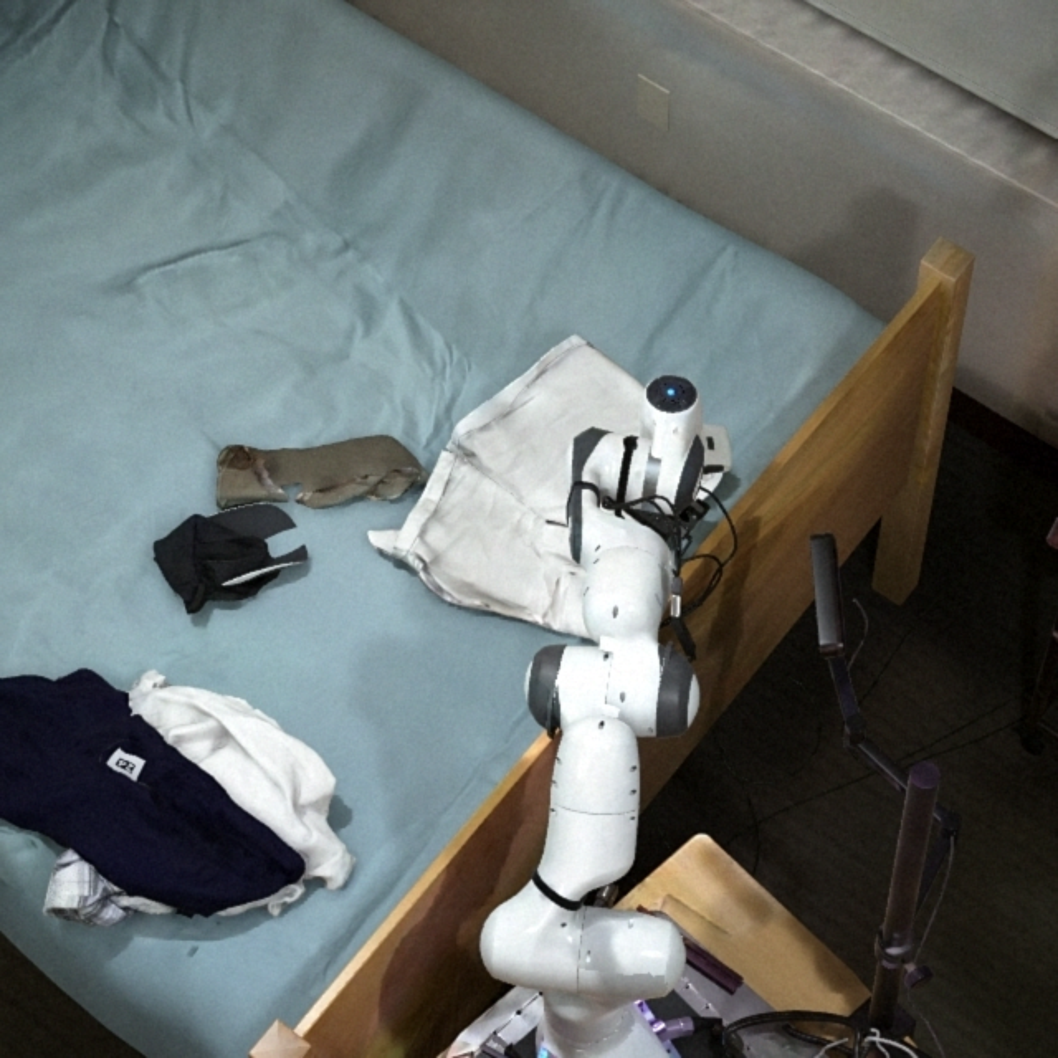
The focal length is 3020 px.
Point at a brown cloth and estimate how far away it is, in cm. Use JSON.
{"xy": [382, 480], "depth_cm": 450.5}
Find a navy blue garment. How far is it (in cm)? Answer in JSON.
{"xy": [124, 824], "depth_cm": 413.6}
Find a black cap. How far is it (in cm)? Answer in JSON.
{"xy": [194, 552], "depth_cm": 441.2}
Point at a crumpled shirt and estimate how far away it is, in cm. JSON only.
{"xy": [86, 895], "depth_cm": 414.0}
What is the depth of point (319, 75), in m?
4.925
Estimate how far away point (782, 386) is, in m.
4.582
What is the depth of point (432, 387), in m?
4.603
